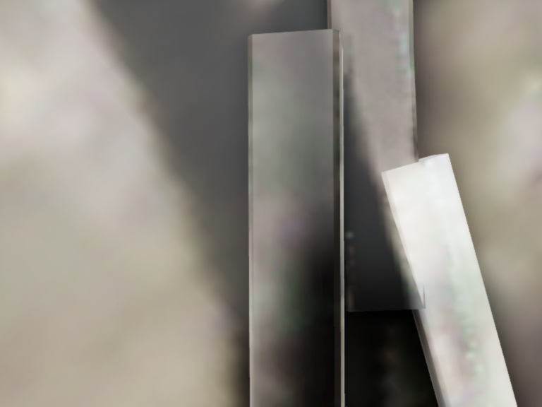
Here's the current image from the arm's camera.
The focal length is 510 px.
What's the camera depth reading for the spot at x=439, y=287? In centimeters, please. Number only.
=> 11.6
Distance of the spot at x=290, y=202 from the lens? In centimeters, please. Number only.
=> 8.4
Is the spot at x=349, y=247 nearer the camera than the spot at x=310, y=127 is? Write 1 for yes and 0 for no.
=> 0
